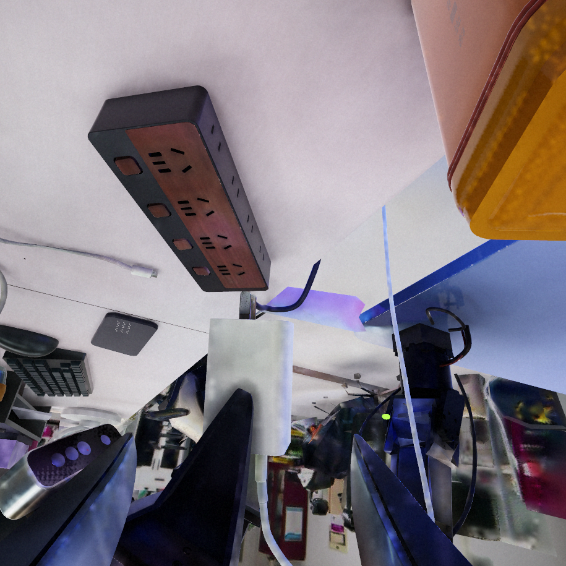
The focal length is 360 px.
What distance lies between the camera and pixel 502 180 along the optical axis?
87 mm

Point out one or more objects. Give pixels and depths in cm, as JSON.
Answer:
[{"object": "black keyboard", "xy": [75, 372], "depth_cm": 73.5}, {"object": "dark rounded slab", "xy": [132, 341], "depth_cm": 58.8}, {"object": "power strip", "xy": [162, 133], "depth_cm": 20.0}]

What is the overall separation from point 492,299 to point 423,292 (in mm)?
77

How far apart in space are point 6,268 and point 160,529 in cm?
39.4

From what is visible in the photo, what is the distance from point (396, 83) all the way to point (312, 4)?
61 mm

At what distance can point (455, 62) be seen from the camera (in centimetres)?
10.8

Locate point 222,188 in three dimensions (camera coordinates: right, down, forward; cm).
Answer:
(-3.9, -6.2, 23.5)

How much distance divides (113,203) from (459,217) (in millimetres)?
1377

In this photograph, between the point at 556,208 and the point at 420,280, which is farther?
the point at 420,280

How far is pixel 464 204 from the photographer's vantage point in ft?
0.333

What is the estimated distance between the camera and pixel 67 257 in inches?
15.20

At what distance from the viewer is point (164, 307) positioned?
0.483 meters

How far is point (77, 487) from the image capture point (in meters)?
0.076

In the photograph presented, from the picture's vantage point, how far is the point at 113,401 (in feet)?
3.735

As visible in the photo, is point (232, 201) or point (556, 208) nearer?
point (556, 208)

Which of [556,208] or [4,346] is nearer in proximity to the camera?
[556,208]

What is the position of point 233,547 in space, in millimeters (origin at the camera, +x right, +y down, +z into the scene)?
(-21, 110, 151)

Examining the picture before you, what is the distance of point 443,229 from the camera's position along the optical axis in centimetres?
146.6
